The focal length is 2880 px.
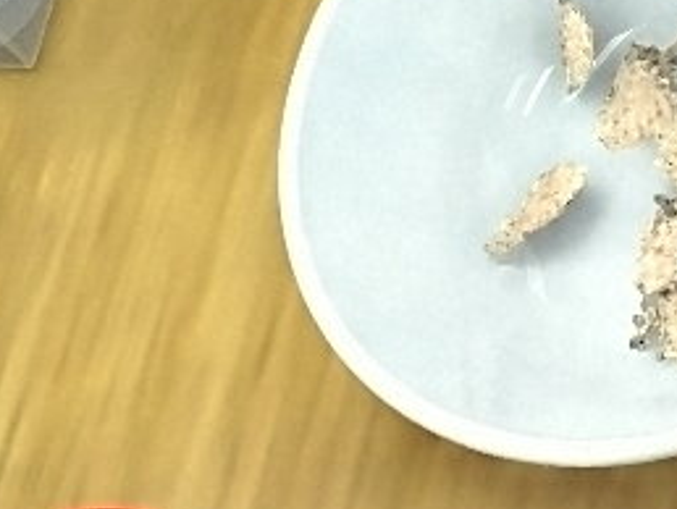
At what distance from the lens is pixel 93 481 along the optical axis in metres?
0.63

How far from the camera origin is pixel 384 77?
0.60 meters

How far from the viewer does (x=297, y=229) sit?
57.4 cm

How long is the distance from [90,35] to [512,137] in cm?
13.1

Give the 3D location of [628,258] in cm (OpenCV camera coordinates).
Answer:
(5.9, 0.1, 58.8)

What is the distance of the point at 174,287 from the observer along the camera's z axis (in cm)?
64.7

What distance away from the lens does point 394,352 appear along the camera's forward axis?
0.56 m

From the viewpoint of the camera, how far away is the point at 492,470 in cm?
58.7

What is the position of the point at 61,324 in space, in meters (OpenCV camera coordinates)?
(-0.063, 0.016, 0.657)

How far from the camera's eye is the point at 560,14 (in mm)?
612

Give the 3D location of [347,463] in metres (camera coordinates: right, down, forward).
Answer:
(0.002, 0.044, 0.604)

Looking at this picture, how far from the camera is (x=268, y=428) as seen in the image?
0.62m

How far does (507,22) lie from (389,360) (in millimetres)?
93

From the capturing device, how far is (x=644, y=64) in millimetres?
603
